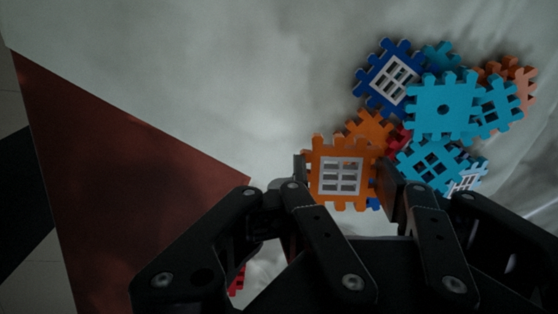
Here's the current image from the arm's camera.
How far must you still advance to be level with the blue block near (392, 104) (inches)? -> 1.5in from the fingertips.
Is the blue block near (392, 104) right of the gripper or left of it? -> It's right for the blue block near (392, 104).
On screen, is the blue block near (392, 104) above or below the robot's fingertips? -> The blue block near (392, 104) appears above the robot's fingertips in the frame.
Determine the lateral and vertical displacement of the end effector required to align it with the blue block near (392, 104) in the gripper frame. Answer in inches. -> Move 1.6in right and 1.2in up.
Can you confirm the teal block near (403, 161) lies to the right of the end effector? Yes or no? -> Yes.
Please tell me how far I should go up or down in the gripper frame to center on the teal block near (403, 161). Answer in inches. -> Go 0.5in down.
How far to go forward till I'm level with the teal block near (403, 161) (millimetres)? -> That'd be 37mm.
